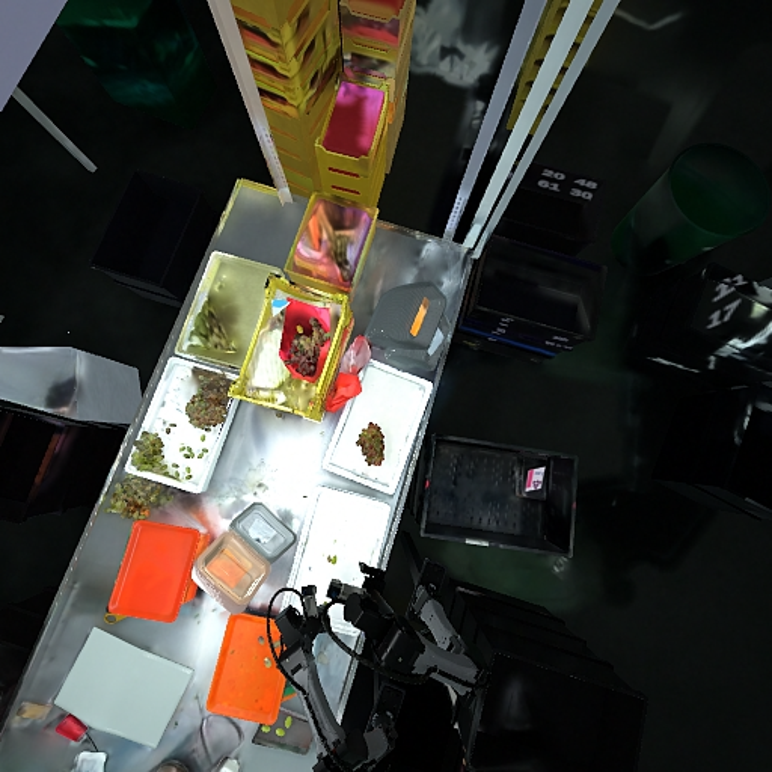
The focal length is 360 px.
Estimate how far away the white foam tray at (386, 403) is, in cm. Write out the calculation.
Actual size ≈ 46.0 cm
Edges: (357, 480), (399, 371)
Size in the image = √((399 − 357)² + (480 − 371)²) = 117 px
Depth = focal length × actual size ÷ size in the image = 360 × 46.0 ÷ 117 = 141.5 cm
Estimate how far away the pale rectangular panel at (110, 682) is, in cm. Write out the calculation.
Actual size ≈ 39.0 cm
Edges: (73, 664), (173, 713)
Size in the image = √((173 − 73)² + (713 − 664)²) = 111 px
Depth = focal length × actual size ÷ size in the image = 360 × 39.0 ÷ 111 = 126.5 cm
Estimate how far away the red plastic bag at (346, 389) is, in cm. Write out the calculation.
Actual size ≈ 14.8 cm
Edges: (337, 410), (353, 375)
Size in the image = √((353 − 337)² + (410 − 375)²) = 38 px
Depth = focal length × actual size ÷ size in the image = 360 × 14.8 ÷ 38 = 140.2 cm
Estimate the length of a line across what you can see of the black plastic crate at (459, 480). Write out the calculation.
Actual size ≈ 61.9 cm
Edges: (422, 484), (575, 506)
Size in the image = √((575 − 422)² + (506 − 484)²) = 155 px
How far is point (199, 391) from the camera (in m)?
1.345
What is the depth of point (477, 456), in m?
1.622
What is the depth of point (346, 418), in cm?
140.0
